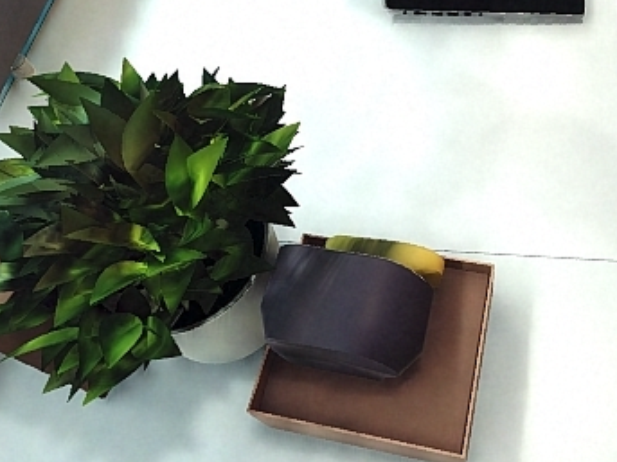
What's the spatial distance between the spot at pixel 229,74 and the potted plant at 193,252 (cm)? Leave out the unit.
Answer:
38.6
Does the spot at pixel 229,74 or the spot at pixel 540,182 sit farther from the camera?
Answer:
spot at pixel 229,74
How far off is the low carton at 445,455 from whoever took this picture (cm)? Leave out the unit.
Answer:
47.8
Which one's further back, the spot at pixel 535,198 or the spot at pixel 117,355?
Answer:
spot at pixel 535,198
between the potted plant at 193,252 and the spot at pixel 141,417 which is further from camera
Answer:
spot at pixel 141,417
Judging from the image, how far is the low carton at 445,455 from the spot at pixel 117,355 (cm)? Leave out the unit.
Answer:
23.7
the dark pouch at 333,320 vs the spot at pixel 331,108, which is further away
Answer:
spot at pixel 331,108
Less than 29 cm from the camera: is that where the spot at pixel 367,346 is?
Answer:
nope
